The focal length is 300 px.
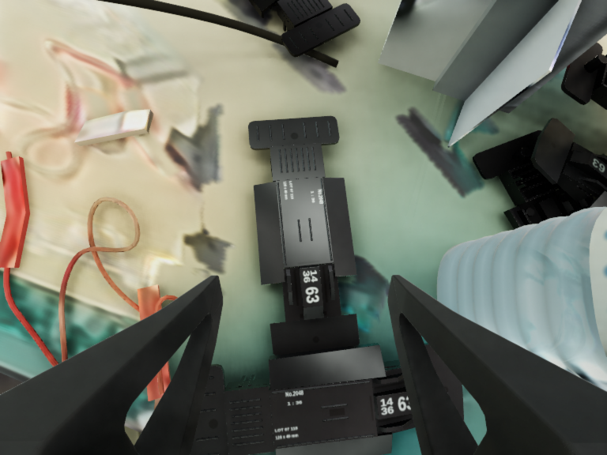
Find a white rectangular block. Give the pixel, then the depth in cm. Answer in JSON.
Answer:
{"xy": [132, 123], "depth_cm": 16.9}

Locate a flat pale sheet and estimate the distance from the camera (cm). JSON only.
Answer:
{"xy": [540, 46], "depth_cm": 12.1}

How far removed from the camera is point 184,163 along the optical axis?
6.74 inches

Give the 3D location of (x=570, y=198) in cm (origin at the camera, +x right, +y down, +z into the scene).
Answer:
(15.3, -1.6, 17.0)

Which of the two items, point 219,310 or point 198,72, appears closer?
point 219,310

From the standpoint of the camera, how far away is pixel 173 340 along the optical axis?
0.259 feet

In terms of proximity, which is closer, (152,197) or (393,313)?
(393,313)

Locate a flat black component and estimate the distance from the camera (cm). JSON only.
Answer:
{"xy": [311, 235], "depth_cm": 15.0}

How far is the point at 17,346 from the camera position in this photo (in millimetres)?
147

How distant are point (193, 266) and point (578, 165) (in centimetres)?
21.0

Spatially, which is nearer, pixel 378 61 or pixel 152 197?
pixel 152 197

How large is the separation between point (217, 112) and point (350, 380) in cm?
16.2

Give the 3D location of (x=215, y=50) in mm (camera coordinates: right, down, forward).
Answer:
(-56, -112, 188)

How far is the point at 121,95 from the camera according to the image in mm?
178

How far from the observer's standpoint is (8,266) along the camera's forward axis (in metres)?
0.15

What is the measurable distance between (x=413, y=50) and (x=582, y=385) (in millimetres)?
181

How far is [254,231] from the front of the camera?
16.5cm

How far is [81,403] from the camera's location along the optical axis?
1.95 inches

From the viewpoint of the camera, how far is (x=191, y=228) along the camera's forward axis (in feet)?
0.54

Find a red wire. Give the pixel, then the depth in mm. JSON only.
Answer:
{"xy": [16, 202], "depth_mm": 159}

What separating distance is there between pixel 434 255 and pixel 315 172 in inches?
3.19
